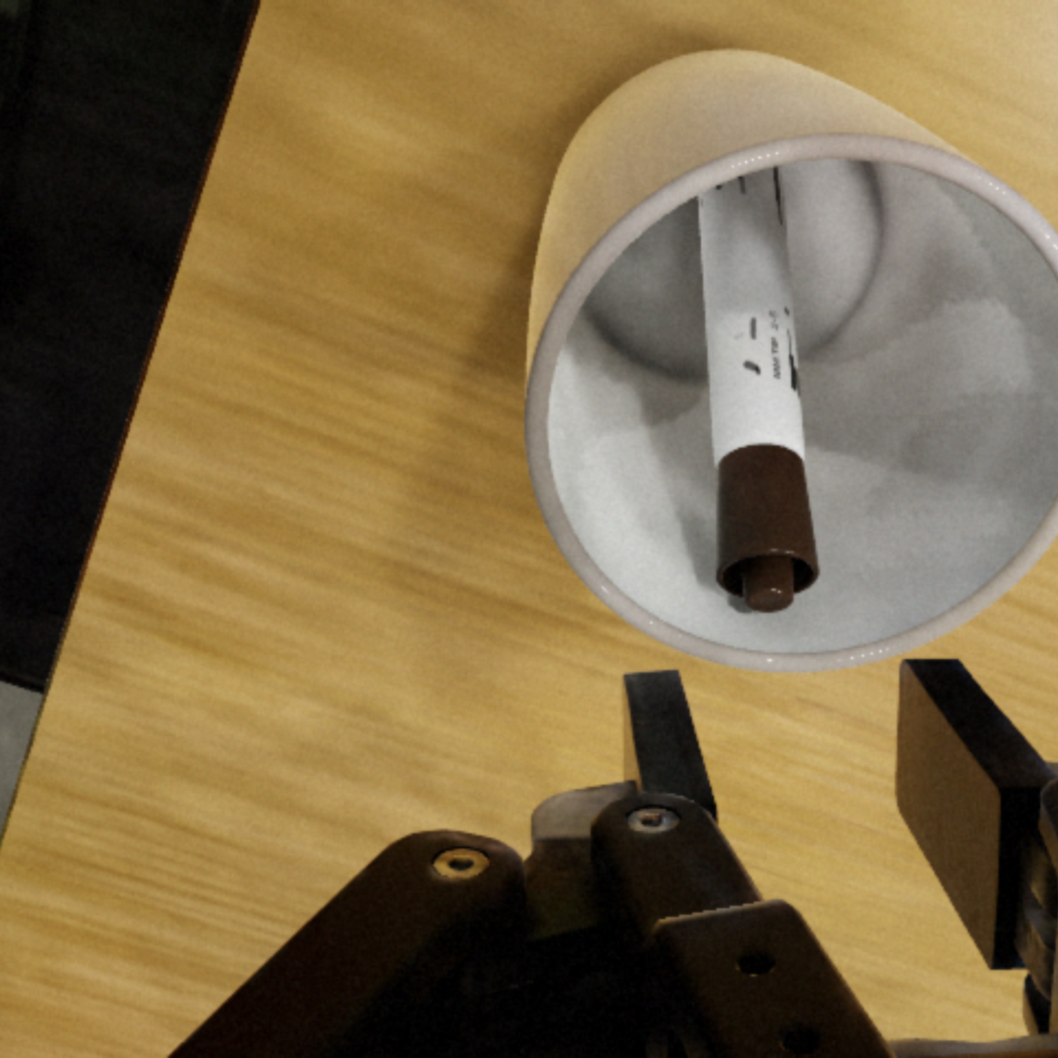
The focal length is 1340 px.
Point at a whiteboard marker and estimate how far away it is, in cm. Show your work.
Position in the image: (730, 219)
Opposite edges: (705, 318), (792, 312)
Apparent size = √((792 − 705)² + (318 − 312)²) = 87 px
True size ≈ 1.7 cm
Depth = focal length × true size / apparent size = 1340 × 1.7 / 87 = 26.2 cm
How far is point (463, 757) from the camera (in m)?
0.39
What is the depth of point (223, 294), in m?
0.32
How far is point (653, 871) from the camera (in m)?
0.12
